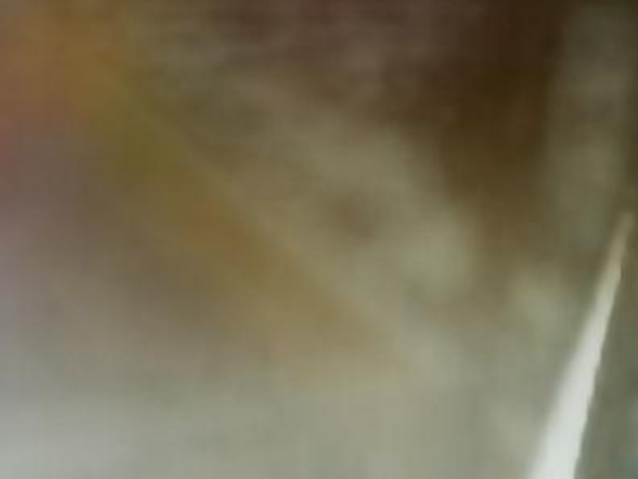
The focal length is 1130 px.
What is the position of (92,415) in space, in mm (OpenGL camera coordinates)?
(-73, -56, -365)

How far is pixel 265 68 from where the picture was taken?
1.132 ft

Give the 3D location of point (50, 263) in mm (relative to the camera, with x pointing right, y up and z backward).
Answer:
(-80, -7, -337)

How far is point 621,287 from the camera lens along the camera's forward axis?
462 millimetres

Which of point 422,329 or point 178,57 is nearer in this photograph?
point 178,57

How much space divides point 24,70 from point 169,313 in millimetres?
94

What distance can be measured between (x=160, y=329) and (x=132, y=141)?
6.6 cm

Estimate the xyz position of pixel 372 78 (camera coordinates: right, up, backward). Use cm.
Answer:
(1.7, 5.2, -36.5)

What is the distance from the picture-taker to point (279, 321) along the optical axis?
0.39 meters

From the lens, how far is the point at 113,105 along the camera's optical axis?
0.33 meters

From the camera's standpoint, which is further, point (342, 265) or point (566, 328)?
point (566, 328)

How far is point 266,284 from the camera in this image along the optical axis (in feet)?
1.24

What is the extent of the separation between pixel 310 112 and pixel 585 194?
129 millimetres

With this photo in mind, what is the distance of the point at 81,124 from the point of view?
0.32 m

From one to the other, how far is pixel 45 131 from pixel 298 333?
118mm

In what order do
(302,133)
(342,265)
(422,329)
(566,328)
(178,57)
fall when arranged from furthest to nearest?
1. (566,328)
2. (422,329)
3. (342,265)
4. (302,133)
5. (178,57)

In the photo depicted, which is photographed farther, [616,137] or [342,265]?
[616,137]

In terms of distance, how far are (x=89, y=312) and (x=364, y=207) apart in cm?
9.9

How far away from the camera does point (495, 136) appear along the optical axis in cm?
39.9

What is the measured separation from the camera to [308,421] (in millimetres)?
410

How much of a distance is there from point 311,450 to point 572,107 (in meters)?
0.16

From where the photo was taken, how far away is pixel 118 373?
1.192ft

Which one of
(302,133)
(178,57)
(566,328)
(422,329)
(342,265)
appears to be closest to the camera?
(178,57)
